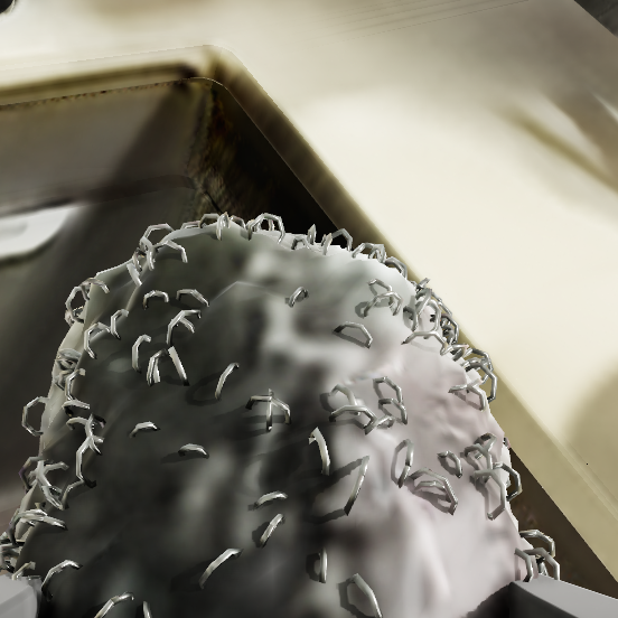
Input: Where along the depth axis is pixel <244, 540>, counting from the camera?
A) 11.7 cm
B) 25.9 cm
C) 17.4 cm
D) 7.9 cm
Output: D)
Input: what depth is the steel wool scourer at <254, 394> at
A) 8.5 cm
B) 4.3 cm
Output: A)
Input: From where this photo was taken, how far away is pixel <438, 470>?
A) 4.9 cm
B) 14.3 cm
C) 2.8 cm
D) 8.3 cm
Output: D)
Input: When you look at this picture and think about how far things are from the camera, which would you say is nearer, pixel <155, 535> or pixel <102, 198>?
A) pixel <155, 535>
B) pixel <102, 198>
Output: A)
Input: Estimate depth: pixel <82, 195>.
A) 20.6 cm
B) 33.7 cm
Output: B)
Input: In three-dimensional space, how far apart are the steel wool scourer at <254, 394> and pixel <438, 470>?
A) 1.4 cm
B) 2.7 cm
Output: A)
Input: Could you tell me how far apart pixel <413, 458> and pixel <102, 198> really are?
A) 17.1 cm
B) 6.9 cm
C) 27.0 cm
D) 10.9 cm
Output: C)
Input: How far into the scene is pixel <413, 458>, counting from the camera?
A) 13.9 cm
B) 5.0 cm
C) 8.3 cm
D) 23.2 cm
Output: C)
